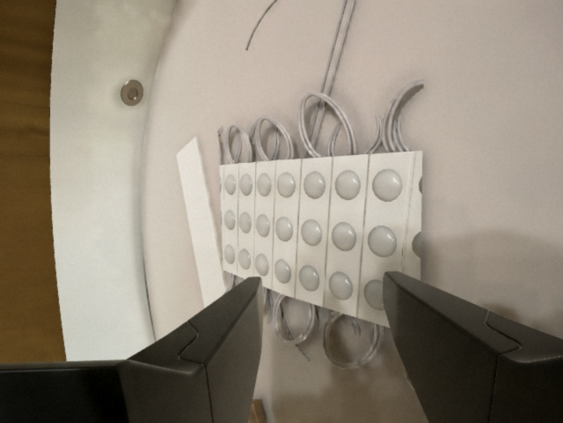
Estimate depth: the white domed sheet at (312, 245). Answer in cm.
18.8 cm
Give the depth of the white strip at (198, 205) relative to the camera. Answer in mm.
290 mm
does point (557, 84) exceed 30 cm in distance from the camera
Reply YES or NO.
NO
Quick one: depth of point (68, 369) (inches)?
1.4 in
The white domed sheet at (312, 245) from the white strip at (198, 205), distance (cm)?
13.4 cm
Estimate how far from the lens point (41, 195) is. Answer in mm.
392 mm
